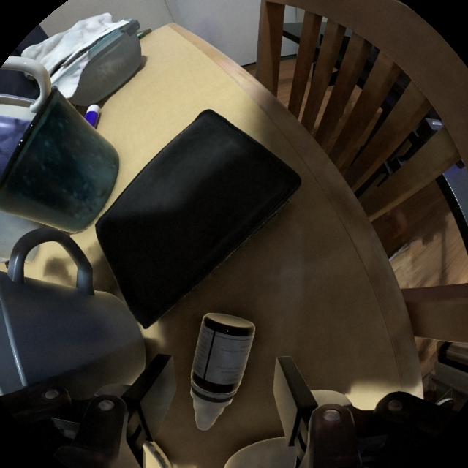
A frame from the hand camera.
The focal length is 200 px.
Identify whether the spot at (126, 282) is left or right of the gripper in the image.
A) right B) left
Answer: B
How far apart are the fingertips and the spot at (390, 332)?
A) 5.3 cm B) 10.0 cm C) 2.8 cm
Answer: B
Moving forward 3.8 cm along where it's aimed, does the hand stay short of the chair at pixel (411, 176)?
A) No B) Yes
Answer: A
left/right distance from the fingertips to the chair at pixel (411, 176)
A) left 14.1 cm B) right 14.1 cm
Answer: B
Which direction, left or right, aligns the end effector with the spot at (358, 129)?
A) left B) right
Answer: B
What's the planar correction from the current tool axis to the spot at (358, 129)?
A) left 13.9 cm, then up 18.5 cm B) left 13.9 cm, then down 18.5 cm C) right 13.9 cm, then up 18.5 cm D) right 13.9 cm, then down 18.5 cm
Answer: C
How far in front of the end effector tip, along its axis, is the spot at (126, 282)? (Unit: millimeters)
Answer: 11 mm
